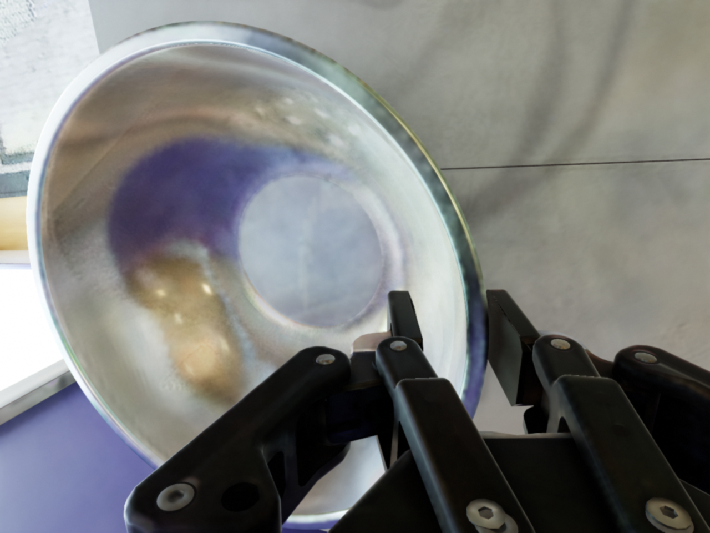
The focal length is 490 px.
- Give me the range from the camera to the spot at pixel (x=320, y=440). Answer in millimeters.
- 119 millimeters.
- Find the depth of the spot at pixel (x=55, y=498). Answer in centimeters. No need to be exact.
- 41 centimeters.
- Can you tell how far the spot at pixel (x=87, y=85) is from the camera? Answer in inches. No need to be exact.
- 7 inches.
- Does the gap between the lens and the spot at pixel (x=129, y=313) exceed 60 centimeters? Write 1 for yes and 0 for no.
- 0
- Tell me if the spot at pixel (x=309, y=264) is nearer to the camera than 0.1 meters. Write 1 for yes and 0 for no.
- 0
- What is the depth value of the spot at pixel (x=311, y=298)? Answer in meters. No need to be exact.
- 0.26 meters.
